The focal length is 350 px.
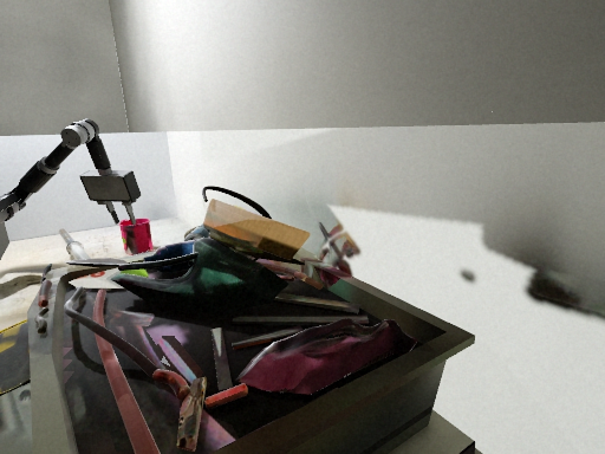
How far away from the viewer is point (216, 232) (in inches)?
23.50

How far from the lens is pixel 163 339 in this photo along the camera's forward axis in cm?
50.9

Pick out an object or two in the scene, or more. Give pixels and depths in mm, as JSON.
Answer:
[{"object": "thin grey rod", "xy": [268, 319], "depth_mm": 546}, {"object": "thin bar", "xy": [353, 307], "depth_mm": 576}, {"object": "maroon cloth", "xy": [350, 345], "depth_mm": 442}]

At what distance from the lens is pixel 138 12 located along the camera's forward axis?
1.753m

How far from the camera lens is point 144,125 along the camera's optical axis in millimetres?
2126

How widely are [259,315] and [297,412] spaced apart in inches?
9.86

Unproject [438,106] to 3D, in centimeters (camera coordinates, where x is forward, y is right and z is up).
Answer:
(44.5, 17.3, 15.2)

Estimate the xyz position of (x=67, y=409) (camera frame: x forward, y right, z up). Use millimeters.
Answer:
(401, -269, -209)

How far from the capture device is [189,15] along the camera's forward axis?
1151 millimetres

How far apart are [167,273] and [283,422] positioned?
1.674 ft

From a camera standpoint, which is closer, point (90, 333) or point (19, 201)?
point (90, 333)

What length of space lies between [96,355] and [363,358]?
1.179 ft

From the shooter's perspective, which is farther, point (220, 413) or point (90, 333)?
point (90, 333)

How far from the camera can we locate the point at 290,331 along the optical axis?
514 mm

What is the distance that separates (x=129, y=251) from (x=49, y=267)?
57.1cm

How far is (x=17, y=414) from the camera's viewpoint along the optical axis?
1.329 feet

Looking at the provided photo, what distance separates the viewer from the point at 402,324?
519 millimetres

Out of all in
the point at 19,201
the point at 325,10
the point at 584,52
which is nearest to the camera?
the point at 584,52
